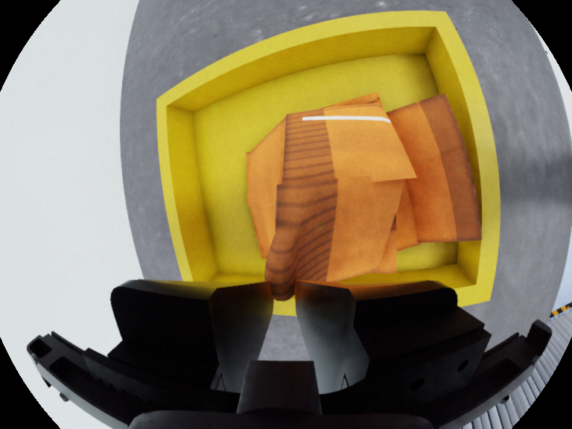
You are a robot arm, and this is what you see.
For pixel (236, 58) and the orange garment near (323, 168), which is farther from the camera? pixel (236, 58)
Depth check: which is nearer the camera, pixel (389, 210) or pixel (151, 51)? pixel (389, 210)
Distance of pixel (275, 23) from the lens, in centimetres? Number only. 20.9
Is pixel (350, 248) less than 10 cm out from the lens? No
the camera and pixel (217, 35) less than 10 cm apart? No
